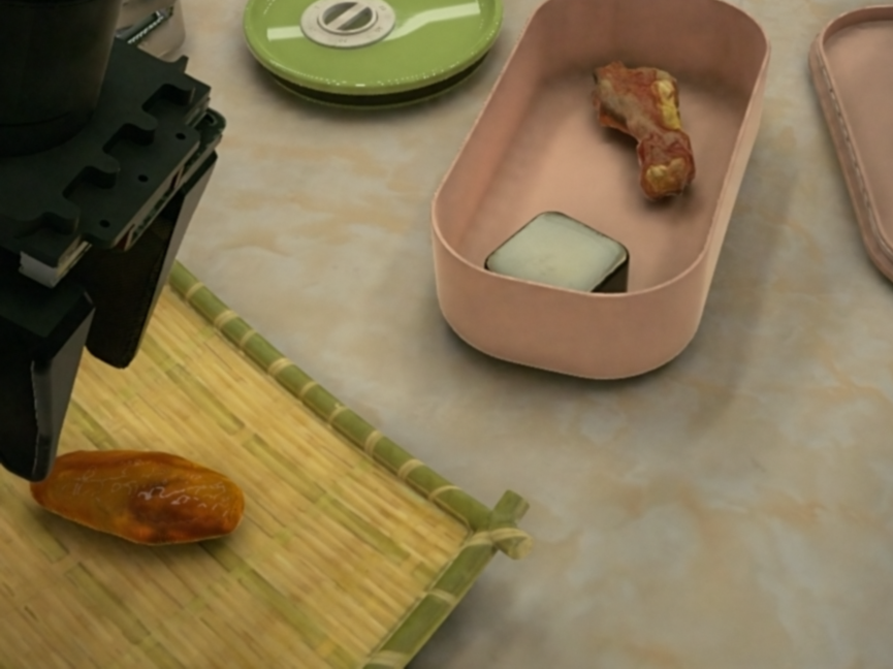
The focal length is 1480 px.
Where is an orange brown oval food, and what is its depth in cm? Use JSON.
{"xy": [81, 484], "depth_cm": 46.0}
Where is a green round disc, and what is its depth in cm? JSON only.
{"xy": [310, 8], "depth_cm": 67.3}
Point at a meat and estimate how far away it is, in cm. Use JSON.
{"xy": [669, 167], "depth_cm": 57.5}
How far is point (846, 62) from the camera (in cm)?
65.2
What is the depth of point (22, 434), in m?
0.397
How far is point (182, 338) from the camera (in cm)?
52.1
